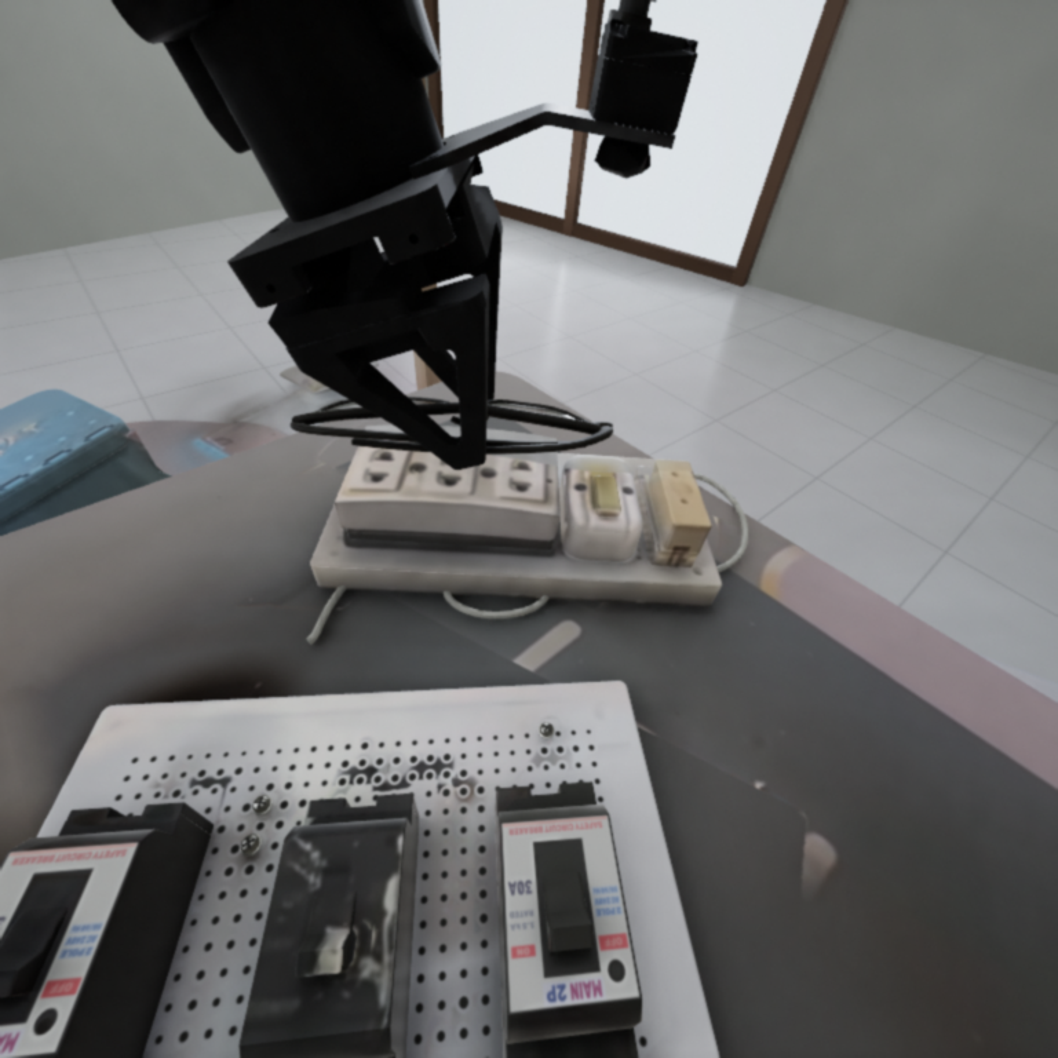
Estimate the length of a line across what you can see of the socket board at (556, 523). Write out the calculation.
Physical size ≈ 18.8 cm
Endpoints: (317, 547), (706, 509)
Apparent size = √((706 − 317)² + (547 − 509)²) = 391 px
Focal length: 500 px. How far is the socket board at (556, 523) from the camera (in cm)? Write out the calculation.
Distance from the camera = focal length × physical size ÷ apparent size = 500 × 18.8 ÷ 391 = 24.0 cm
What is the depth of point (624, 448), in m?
0.349
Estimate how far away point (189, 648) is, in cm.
22.0
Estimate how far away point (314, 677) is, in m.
0.215
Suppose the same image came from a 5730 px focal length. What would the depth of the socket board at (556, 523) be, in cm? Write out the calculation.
Distance from the camera = focal length × physical size ÷ apparent size = 5730 × 18.8 ÷ 391 = 275.5 cm
